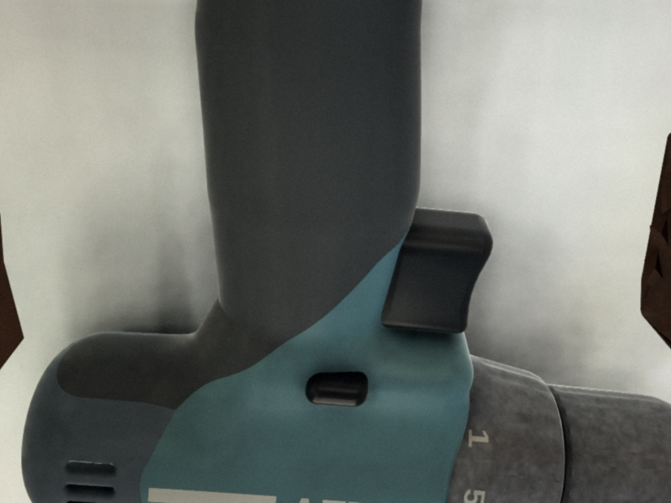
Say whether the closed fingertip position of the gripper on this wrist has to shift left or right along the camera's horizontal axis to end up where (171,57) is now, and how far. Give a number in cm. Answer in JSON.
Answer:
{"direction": "left", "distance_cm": 4.1}

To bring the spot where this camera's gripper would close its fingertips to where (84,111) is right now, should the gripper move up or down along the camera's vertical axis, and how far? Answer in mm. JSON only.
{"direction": "up", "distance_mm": 37}

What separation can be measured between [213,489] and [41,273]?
87 mm

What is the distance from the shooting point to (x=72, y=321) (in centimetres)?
22.2

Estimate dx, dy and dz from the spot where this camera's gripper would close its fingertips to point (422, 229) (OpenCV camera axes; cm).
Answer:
(2.2, -0.4, 7.4)

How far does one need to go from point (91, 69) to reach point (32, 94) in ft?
0.06

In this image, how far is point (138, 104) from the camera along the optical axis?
0.19 m

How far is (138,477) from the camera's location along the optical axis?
0.587 feet

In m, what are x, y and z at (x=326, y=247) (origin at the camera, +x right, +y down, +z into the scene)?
(-0.002, -0.001, 0.150)

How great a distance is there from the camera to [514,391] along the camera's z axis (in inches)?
7.84

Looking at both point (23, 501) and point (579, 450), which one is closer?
point (579, 450)

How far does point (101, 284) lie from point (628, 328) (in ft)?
0.57

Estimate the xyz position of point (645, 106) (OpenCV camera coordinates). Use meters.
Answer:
(0.087, -0.041, 0.193)

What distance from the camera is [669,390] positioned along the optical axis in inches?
9.81

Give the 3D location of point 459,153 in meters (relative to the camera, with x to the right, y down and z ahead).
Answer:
(0.036, -0.028, 0.198)

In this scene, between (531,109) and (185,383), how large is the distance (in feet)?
0.40

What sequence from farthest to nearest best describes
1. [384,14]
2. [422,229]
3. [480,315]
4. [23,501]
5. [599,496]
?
[23,501], [480,315], [599,496], [422,229], [384,14]

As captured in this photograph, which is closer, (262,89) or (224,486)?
(262,89)

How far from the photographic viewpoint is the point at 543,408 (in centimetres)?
19.8

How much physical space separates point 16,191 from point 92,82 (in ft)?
0.14

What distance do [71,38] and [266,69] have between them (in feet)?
0.24

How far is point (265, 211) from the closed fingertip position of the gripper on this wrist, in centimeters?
5.8

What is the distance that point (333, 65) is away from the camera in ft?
0.42

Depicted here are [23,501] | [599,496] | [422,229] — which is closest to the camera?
[422,229]

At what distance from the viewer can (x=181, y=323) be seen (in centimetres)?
22.4

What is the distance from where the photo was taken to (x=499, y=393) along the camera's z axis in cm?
19.7

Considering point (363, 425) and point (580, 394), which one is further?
point (580, 394)
